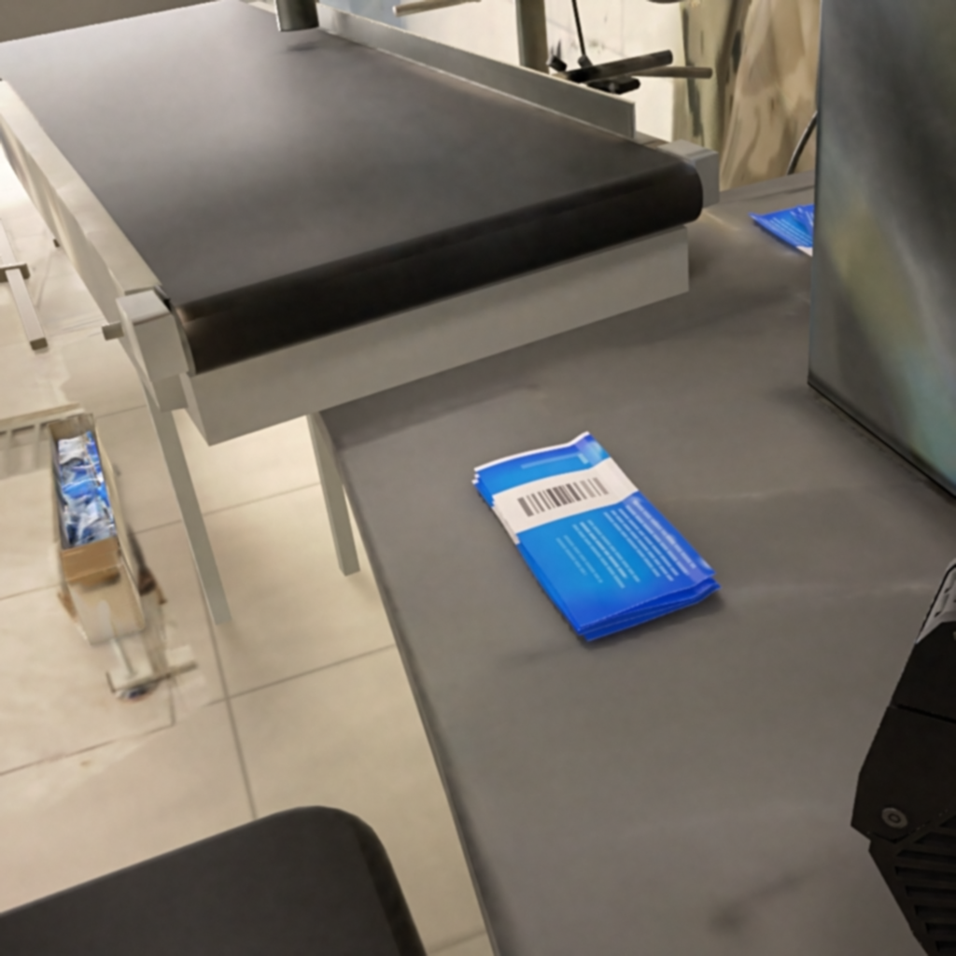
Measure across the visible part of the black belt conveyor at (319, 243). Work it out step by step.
True span ≈ 34.2 cm
Edge pixels: (105, 340), (635, 102)
Span in the image = √((635 − 105)² + (340 − 102)²) = 581 px
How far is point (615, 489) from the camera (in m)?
0.491
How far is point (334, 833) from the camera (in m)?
0.870
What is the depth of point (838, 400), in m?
0.532
